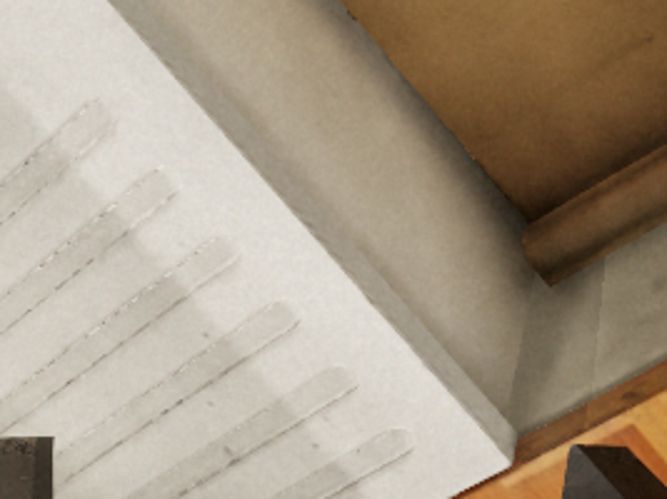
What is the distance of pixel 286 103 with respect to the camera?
30.1 cm

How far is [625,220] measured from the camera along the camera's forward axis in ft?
1.099

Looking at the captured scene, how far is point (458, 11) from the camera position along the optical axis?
13.36 inches

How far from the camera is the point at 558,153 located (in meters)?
0.352

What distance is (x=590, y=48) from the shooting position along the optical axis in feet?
1.099

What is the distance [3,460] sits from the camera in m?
0.147

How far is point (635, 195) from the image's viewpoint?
0.333 metres

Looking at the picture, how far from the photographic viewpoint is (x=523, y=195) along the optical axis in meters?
0.362

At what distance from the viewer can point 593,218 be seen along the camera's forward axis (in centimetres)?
33.9
